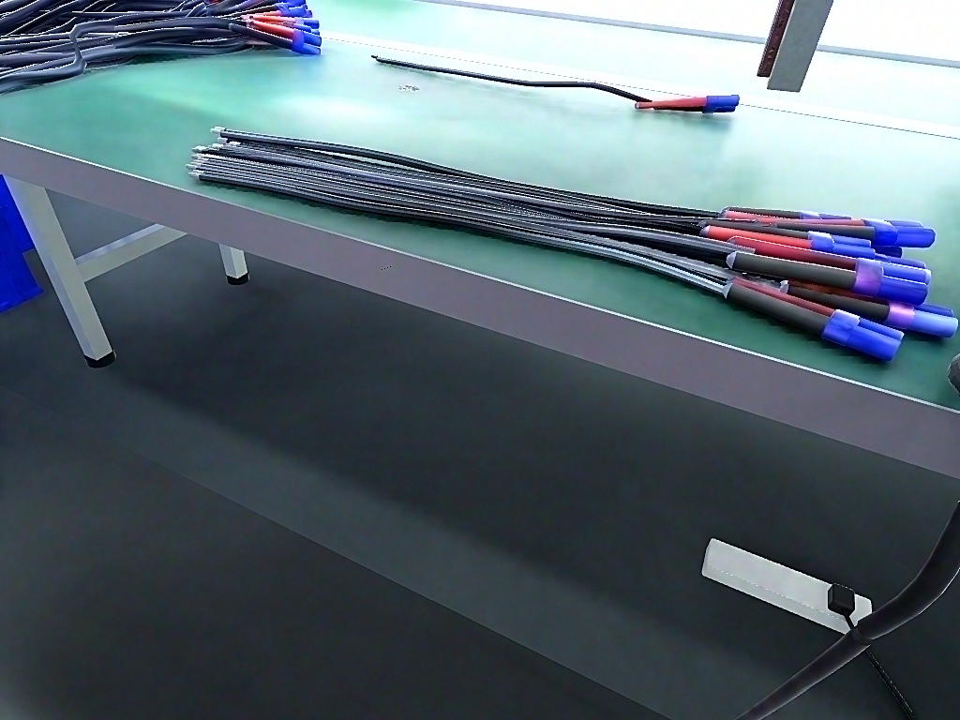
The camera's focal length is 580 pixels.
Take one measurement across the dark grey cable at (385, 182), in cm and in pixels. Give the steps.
Actual size ~ 27.8 cm
Edge pixels: (191, 151), (700, 233)
Size in pixels = sqrt((700 - 191)**2 + (233 - 151)**2) = 516 px
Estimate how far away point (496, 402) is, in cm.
130.5
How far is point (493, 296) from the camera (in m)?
0.245
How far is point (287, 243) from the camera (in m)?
0.283
